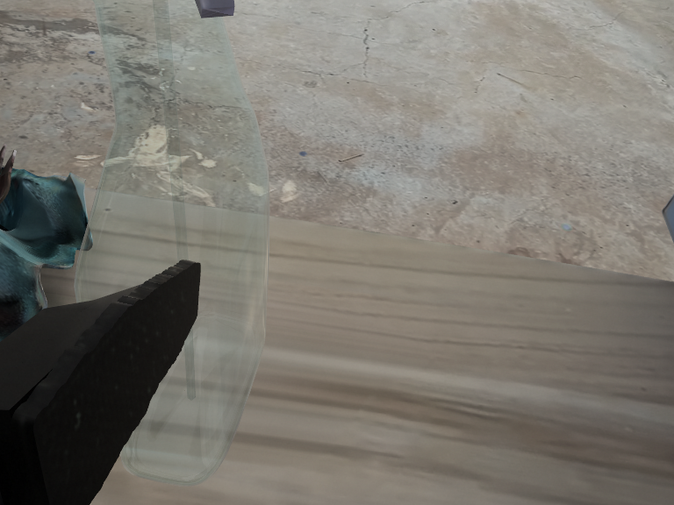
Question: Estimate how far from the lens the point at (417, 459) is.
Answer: 0.285m.

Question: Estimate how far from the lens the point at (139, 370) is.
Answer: 0.097m.

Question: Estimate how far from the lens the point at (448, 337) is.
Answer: 0.335m.

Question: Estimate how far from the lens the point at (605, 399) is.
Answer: 0.320m.

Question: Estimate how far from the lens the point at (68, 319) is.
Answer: 0.091m.

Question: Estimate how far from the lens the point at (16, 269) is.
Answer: 0.290m.

